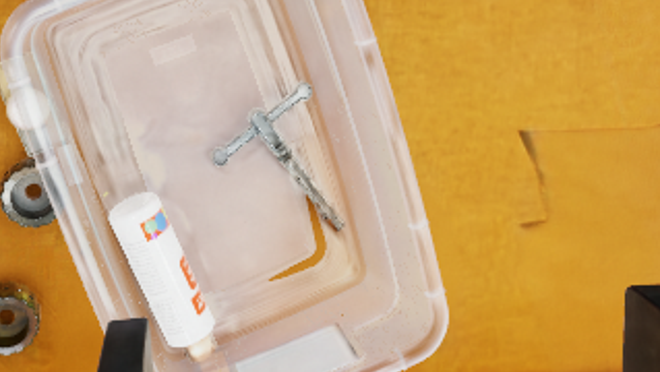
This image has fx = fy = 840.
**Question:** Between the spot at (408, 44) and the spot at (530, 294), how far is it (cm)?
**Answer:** 31.6 cm.

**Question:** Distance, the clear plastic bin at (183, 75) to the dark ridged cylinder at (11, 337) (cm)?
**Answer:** 28.7 cm.

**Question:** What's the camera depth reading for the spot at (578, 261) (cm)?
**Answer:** 97.2 cm.

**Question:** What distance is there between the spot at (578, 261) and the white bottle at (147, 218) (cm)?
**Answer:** 49.2 cm.

